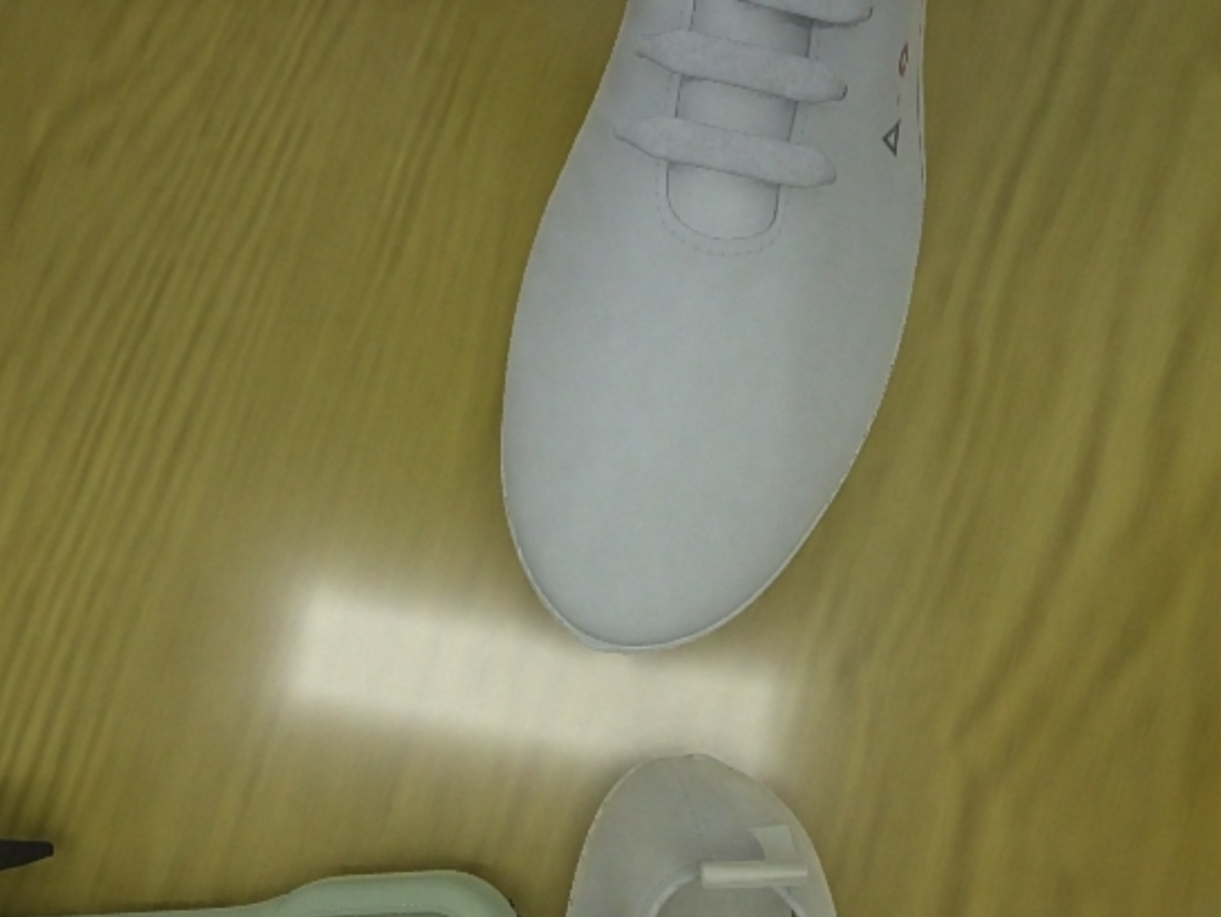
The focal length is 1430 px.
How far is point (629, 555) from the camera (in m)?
0.298
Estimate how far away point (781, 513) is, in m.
0.306
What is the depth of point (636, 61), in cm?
28.2
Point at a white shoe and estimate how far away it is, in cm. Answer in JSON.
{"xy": [703, 325], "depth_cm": 28.7}
